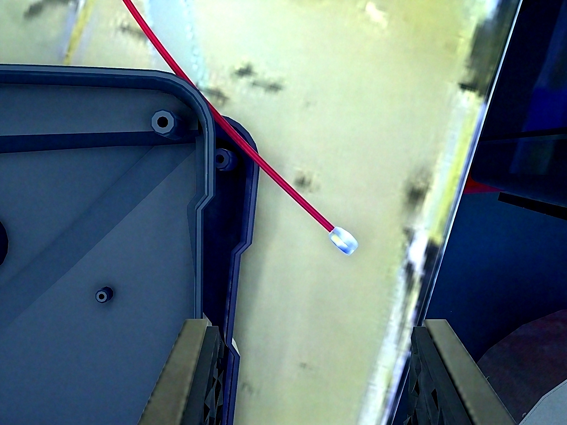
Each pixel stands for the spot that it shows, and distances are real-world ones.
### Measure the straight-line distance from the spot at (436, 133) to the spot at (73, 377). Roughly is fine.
Approximately 6 inches.

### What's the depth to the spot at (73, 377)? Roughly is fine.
Approximately 8 inches.

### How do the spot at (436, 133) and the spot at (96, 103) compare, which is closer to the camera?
The spot at (96, 103).

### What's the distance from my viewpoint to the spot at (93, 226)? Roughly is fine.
Approximately 8 inches.

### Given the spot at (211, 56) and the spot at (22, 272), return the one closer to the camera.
The spot at (22, 272).

